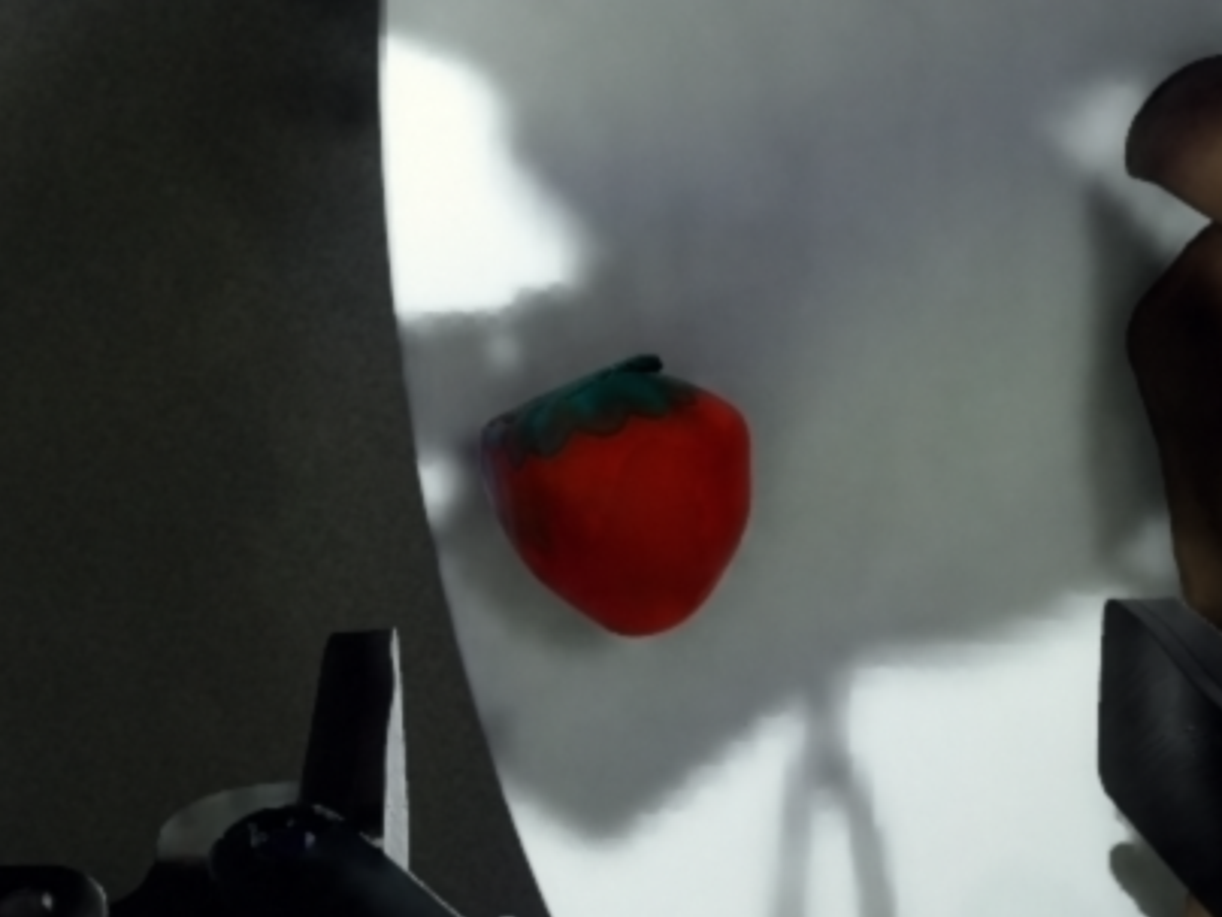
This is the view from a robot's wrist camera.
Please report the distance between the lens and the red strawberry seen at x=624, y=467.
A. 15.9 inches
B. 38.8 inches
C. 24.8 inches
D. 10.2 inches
D.

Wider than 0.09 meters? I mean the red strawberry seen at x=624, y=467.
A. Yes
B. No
B.

